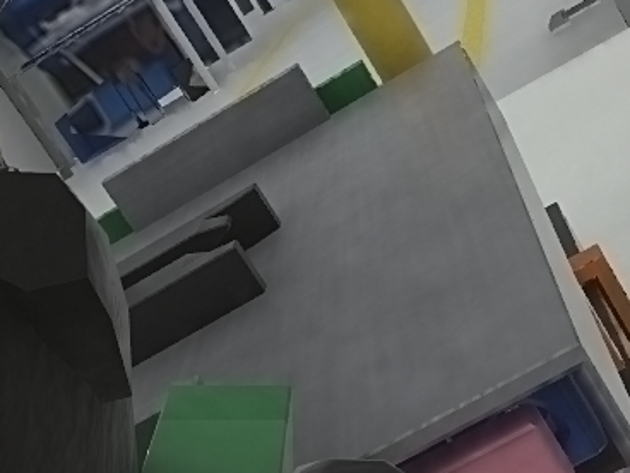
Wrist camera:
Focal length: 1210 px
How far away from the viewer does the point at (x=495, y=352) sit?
12.5cm
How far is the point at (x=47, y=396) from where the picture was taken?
7.9cm
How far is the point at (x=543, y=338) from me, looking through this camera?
12.2cm
